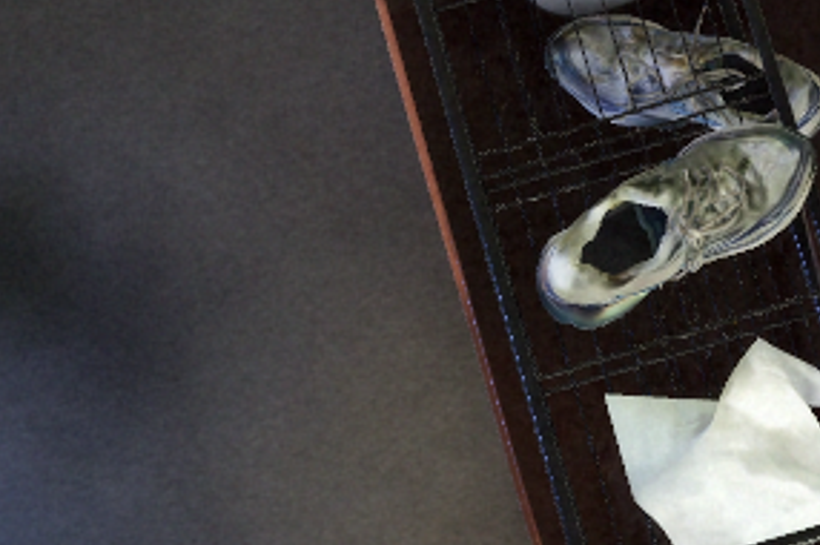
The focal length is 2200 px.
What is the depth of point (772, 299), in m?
2.26
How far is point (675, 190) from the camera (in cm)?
186.6
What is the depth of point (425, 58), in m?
2.30
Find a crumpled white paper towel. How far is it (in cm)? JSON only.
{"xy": [701, 474], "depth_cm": 186.6}
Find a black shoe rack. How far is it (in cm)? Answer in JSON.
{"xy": [531, 385], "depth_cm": 192.0}
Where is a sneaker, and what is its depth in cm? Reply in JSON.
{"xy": [652, 228], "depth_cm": 188.8}
